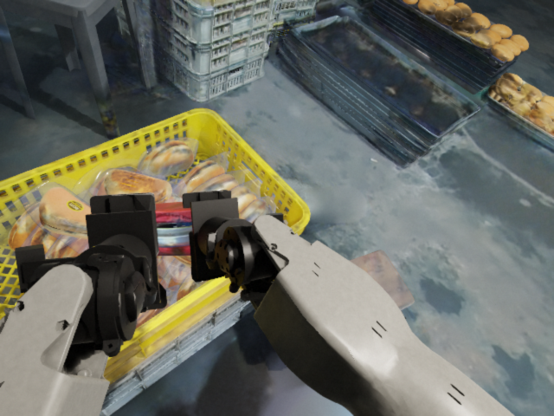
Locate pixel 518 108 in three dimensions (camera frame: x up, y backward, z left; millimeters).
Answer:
(500, -1860, -1220)

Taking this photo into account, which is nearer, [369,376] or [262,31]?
[369,376]

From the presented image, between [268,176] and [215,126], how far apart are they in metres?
0.212

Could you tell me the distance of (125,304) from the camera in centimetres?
26.3

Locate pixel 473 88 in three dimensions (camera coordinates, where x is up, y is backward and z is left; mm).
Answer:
(629, -1951, -1037)

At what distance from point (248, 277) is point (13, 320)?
19.4 cm

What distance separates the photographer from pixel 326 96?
1666mm

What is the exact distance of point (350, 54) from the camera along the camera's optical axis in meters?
1.705

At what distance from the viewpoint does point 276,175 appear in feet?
2.790

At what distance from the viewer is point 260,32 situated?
1.521 metres

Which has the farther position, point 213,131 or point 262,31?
point 262,31

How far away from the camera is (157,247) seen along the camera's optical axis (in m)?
0.412

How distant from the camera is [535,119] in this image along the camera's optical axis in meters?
1.846

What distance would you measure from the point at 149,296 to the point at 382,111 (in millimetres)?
1381

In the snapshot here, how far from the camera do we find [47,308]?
0.224 meters

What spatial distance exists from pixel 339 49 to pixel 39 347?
1.757 metres

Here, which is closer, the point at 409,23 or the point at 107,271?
the point at 107,271
